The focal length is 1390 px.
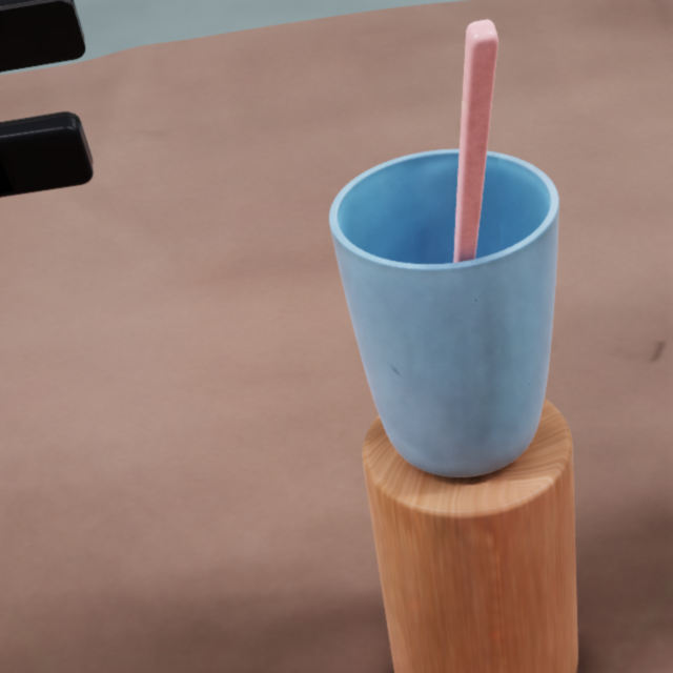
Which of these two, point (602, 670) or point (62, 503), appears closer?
point (602, 670)

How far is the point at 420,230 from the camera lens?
1.725 ft

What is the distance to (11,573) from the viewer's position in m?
0.69

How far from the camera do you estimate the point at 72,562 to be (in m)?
0.69

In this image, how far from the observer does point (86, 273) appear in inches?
35.99

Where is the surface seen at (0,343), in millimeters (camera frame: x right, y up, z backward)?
(-208, -4, -861)

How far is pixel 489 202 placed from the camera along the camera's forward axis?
515mm

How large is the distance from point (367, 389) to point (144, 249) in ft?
0.75

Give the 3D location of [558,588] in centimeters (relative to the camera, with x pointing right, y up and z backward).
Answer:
(8.8, -9.9, -55.0)

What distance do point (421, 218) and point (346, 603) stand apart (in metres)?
0.21

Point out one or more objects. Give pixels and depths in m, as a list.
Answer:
- blue cup (485, 342): 0.470 m
- pink chopstick (465, 240): 0.440 m

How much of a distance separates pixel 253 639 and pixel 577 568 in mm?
154

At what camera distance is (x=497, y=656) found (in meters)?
0.55

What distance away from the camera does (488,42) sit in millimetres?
352

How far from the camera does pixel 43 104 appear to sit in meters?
1.13

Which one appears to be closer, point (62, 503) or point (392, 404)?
point (392, 404)

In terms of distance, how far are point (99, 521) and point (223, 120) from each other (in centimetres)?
44.0

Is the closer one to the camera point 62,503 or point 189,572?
point 189,572
